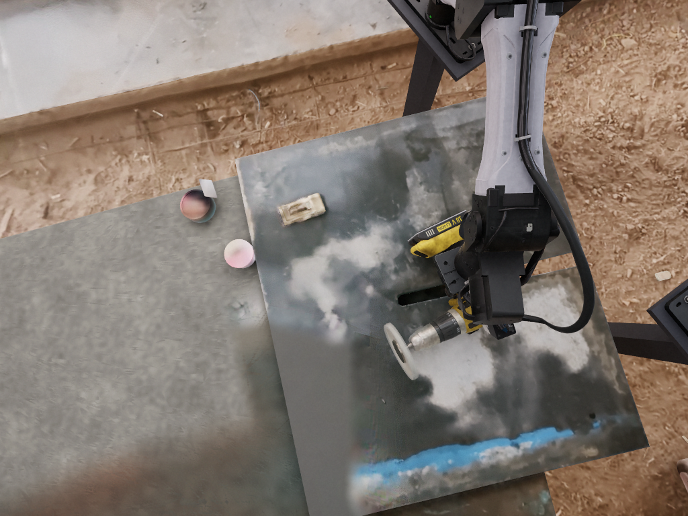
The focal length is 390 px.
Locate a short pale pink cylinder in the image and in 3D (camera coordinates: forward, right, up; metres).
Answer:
(242, 254), at (0.717, -0.187, 0.007)

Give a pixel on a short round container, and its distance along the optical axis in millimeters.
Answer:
(197, 205), 737 millimeters

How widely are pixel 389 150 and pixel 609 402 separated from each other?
0.583m

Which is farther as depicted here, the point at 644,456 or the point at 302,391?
the point at 644,456

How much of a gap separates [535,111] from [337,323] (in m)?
0.454

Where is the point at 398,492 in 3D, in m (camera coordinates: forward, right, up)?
(0.656, 0.091, -0.394)

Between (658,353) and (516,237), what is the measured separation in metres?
0.597

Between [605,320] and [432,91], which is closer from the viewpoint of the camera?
[605,320]

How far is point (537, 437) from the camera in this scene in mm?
659

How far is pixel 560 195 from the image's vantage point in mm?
713

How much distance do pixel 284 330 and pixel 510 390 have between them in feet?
1.333

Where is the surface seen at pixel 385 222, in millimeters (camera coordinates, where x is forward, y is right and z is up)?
(720, 77, 66)

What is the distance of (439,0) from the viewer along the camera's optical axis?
62.8 cm

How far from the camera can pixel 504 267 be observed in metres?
0.456

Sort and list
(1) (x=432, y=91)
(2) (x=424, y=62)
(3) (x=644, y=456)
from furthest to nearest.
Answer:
(3) (x=644, y=456) → (1) (x=432, y=91) → (2) (x=424, y=62)

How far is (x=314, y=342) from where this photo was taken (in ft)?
2.282

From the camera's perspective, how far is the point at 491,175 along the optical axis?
405 mm

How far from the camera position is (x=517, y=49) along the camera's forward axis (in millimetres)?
375

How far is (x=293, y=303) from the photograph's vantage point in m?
0.707
